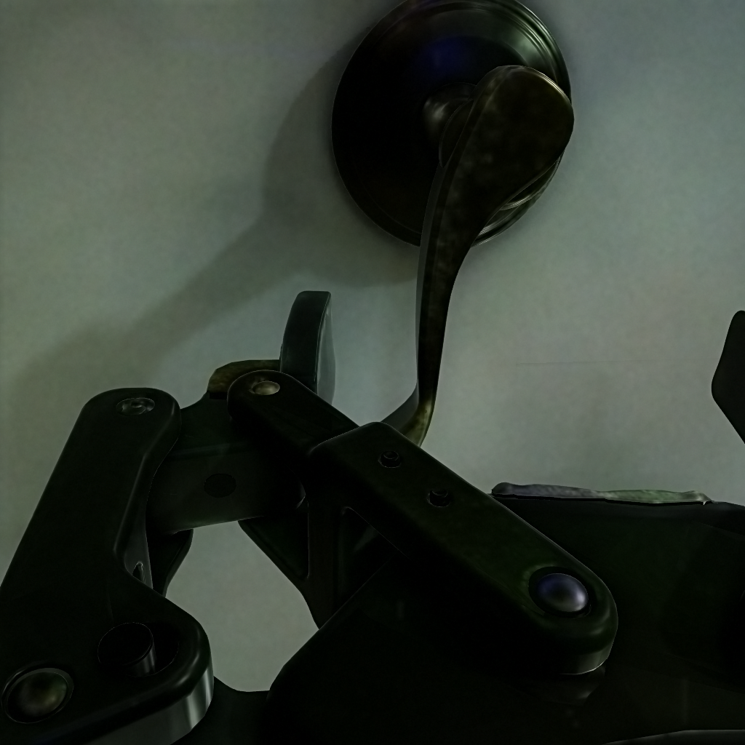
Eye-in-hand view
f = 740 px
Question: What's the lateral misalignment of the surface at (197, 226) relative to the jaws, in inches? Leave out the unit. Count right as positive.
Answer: -3.3

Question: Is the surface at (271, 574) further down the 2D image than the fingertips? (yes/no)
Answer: Yes.

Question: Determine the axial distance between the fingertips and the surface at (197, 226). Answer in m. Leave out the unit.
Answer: 0.047

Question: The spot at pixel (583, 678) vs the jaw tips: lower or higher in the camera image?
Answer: Lower.

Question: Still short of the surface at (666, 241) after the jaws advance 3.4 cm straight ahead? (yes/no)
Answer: Yes.

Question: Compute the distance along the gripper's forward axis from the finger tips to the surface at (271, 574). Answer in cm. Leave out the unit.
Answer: 3.7

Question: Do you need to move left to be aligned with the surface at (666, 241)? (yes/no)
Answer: No.

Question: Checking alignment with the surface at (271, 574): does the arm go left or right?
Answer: left

